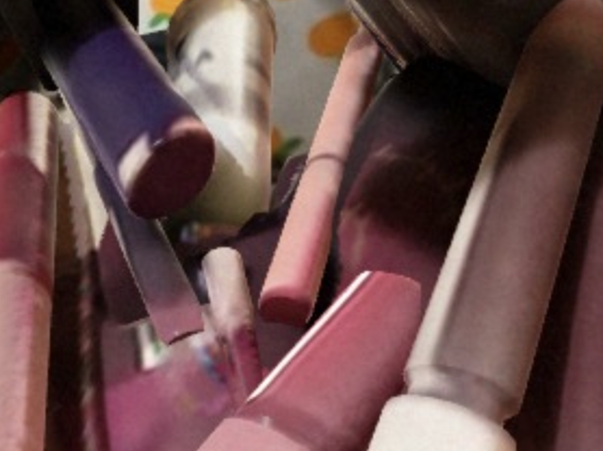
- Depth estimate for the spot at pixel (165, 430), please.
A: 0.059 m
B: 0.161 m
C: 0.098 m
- C
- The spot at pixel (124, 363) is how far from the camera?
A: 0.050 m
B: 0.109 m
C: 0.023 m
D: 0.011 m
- B
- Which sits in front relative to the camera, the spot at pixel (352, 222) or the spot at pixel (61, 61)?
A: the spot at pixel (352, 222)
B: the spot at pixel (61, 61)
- A
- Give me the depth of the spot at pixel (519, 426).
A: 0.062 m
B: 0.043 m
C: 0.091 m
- C
